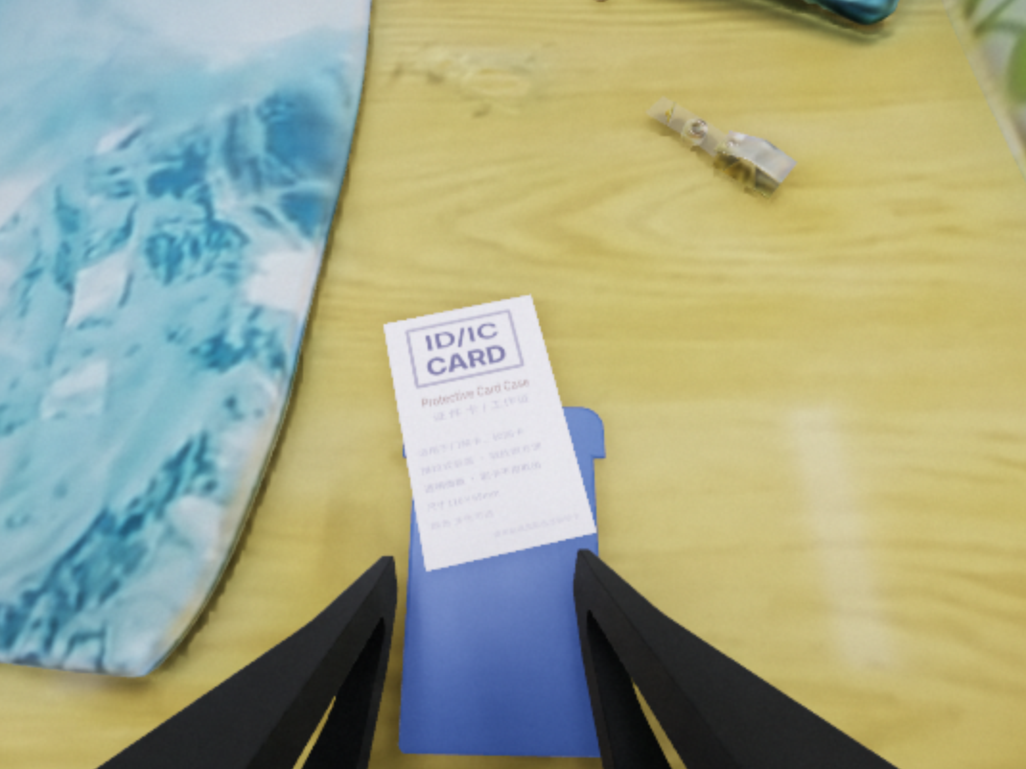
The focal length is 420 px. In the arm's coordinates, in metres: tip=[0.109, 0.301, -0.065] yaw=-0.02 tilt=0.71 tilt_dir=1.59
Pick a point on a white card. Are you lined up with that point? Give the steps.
White card: pixel (443, 365)
Spot straight below the gripper: (486, 566)
Error right in the picture ~ -0.016 m
Error up in the picture ~ 0.067 m
Picture right, in the arm's axes = (cos(yaw), sin(yaw)) = (cos(-0.02), sin(-0.02)) = (1.000, -0.020)
Picture up, in the arm's axes = (-sin(yaw), cos(yaw)) = (0.020, 1.000)
Move = error right * picture right + error up * picture up = -0.016 * (1.000, -0.020) + 0.067 * (0.020, 1.000) = (-0.015, 0.067) m
Goal = tip + move = (0.109, 0.301) + (-0.015, 0.067) = (0.094, 0.368) m
Length of the move = sqrt((-0.015)**2 + 0.067**2) = 0.069 m
Lined up (within 0.02 m)? 0.069 >= 0.02, so no
